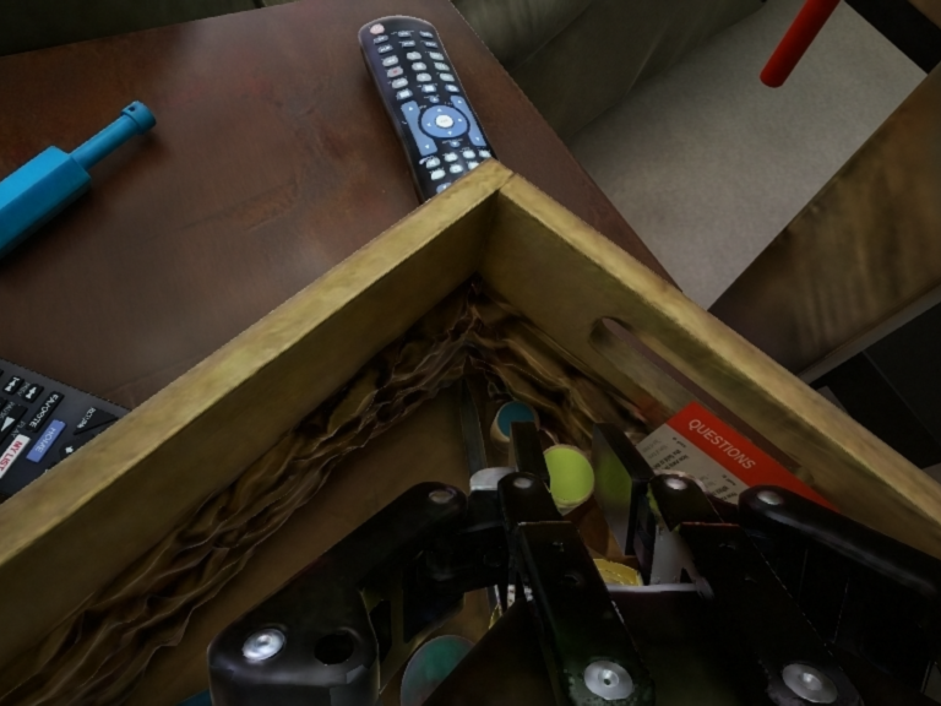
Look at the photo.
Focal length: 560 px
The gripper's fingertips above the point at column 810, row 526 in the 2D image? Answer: yes
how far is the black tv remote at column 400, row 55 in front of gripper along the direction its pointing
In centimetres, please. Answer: 21
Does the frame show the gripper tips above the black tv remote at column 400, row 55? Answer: no
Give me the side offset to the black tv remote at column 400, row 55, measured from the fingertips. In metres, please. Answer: 0.07 left
